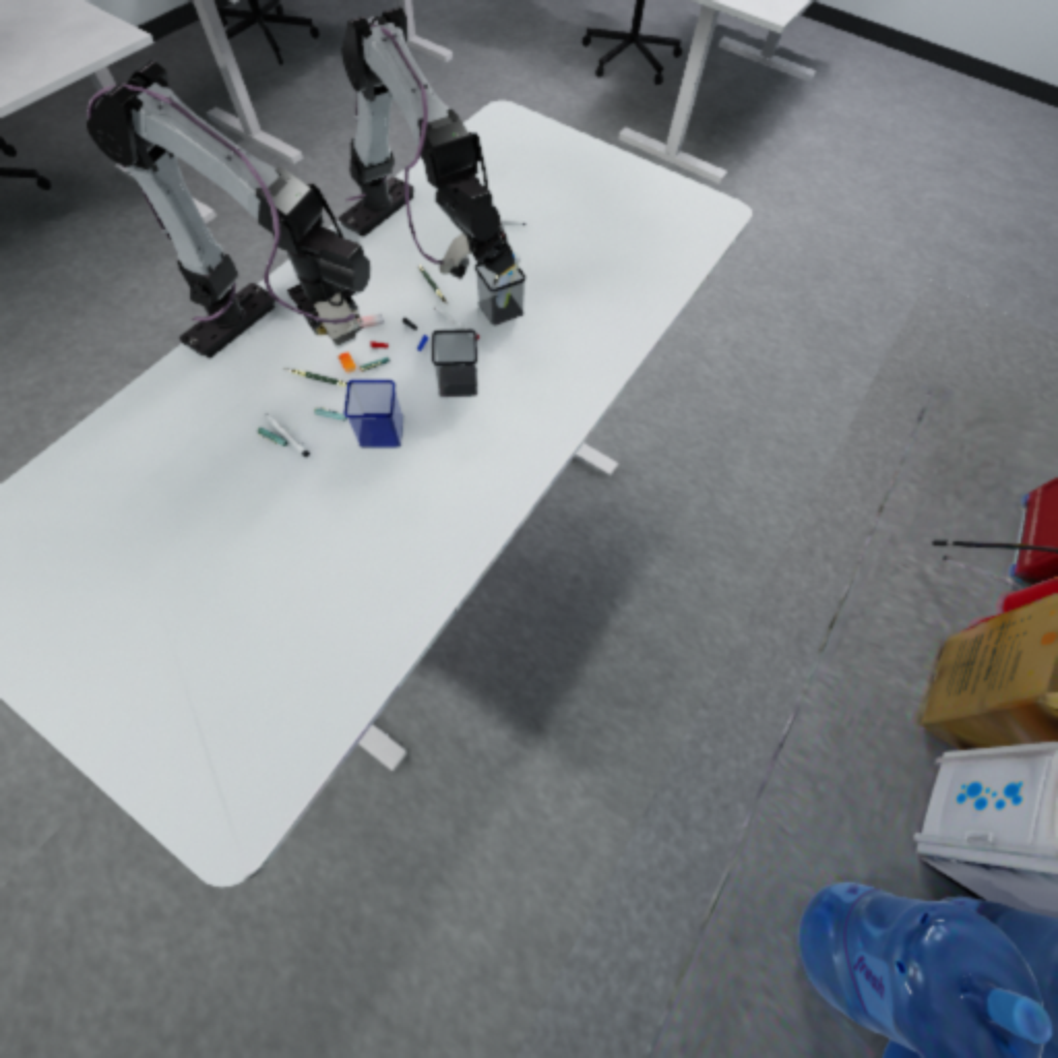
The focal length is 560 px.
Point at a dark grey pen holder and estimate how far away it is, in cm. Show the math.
Position in the image: (461, 350)
Endpoints: (454, 329), (454, 396)
Apparent size = 396 - 329 = 67 px
True size: about 12.5 cm
Depth = focal length * true size / apparent size = 560 * 12.5 / 67 = 104.5 cm
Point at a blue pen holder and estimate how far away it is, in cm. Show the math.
Position in the image: (385, 428)
Endpoints: (372, 380), (372, 448)
Apparent size = 448 - 380 = 68 px
True size: about 12.4 cm
Depth = focal length * true size / apparent size = 560 * 12.4 / 68 = 102.1 cm
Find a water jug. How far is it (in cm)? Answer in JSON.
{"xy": [966, 970], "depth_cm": 116.7}
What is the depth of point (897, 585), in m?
2.066
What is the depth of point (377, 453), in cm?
104.6
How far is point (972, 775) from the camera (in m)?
1.623
